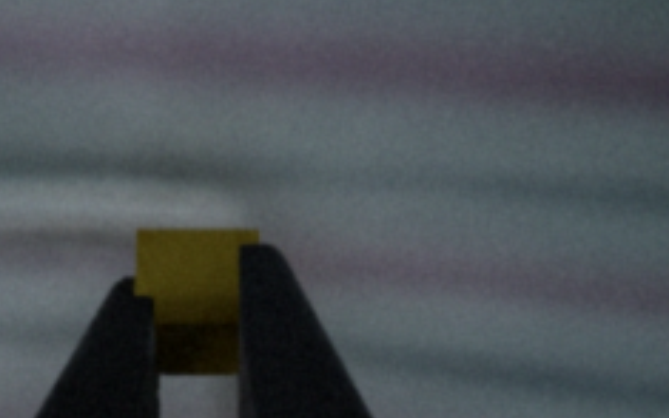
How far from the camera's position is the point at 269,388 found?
0.369 feet

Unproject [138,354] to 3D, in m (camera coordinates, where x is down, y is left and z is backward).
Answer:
(0.011, 0.014, -0.124)

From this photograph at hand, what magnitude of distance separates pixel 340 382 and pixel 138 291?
1.05 inches

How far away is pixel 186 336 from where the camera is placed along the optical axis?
13.6 centimetres

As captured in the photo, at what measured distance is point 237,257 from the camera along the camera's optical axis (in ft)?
0.451

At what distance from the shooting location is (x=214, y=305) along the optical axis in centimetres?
13.5

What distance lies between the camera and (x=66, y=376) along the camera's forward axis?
0.396ft

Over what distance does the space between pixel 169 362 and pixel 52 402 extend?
2.3 centimetres

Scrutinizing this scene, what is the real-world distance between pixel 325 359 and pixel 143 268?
0.081 feet

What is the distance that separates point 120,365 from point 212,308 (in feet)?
0.046

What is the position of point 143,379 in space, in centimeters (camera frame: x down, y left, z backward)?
(1.2, 1.3, -12.1)

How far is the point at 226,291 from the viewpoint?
13.5 cm

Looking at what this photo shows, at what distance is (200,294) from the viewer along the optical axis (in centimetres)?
13.5

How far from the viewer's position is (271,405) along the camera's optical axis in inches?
4.34

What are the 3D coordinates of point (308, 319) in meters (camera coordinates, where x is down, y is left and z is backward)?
(0.008, 0.002, -0.124)

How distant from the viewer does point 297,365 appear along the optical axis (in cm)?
11.6

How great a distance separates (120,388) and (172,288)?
0.018 meters
